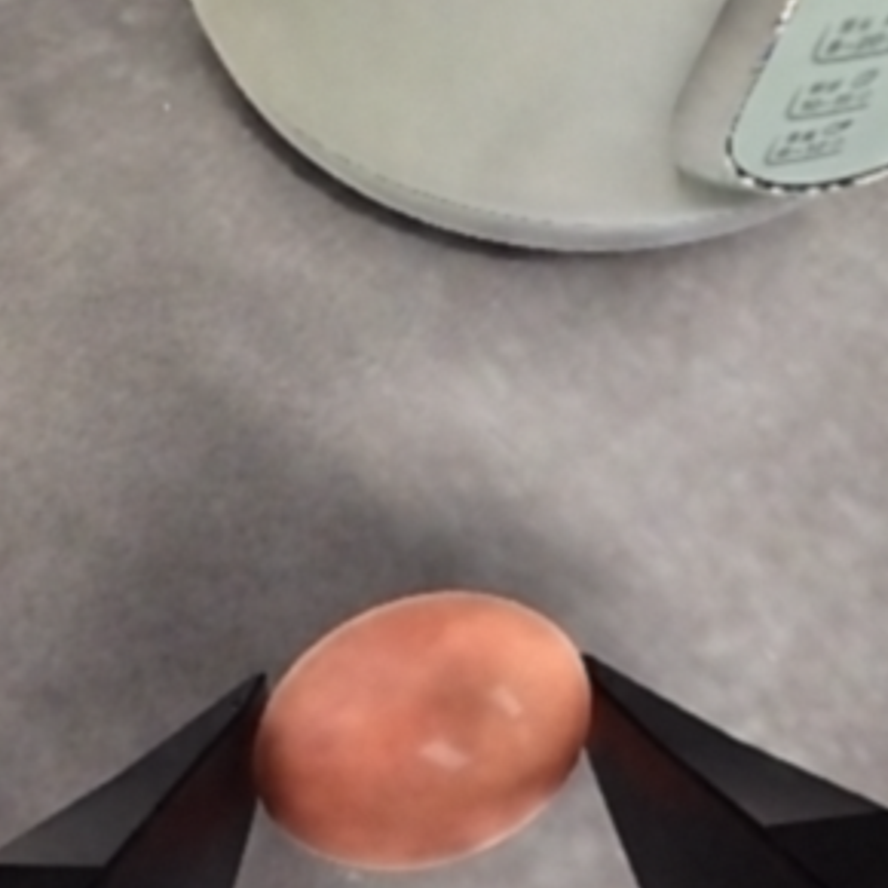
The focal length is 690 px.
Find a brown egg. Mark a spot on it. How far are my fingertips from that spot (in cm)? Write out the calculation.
Where the fingertips would meet: at (421, 699), depth ≈ 13.0 cm
Brown egg: at (359, 730), depth ≈ 9.9 cm
Forward = object depth - fingertip depth = 9.9 - 13.0 = -3.1 cm
Right of the fingertips ≈ -1.0 cm
Down from the fingertips ≈ -0.5 cm
Straight-line distance = sqrt(forward^2 + right^2 + down^2) = sqrt((-3.1)^2 + (-1.0)^2 + (-0.5)^2) = 3.3 cm
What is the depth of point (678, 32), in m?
0.126
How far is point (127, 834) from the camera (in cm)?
7.8
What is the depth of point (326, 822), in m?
0.100
